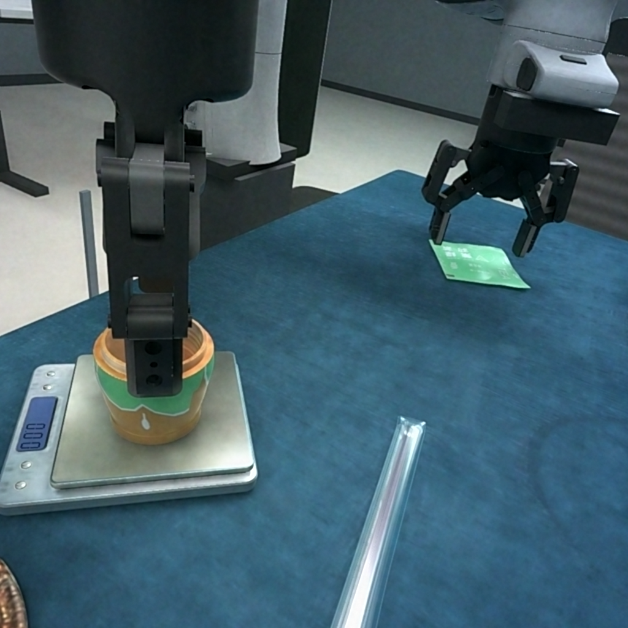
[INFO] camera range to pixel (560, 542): 274mm
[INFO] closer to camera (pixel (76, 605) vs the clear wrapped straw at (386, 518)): pixel (76, 605)
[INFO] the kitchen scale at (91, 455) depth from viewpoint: 254mm
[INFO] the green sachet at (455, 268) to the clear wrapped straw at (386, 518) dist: 347mm
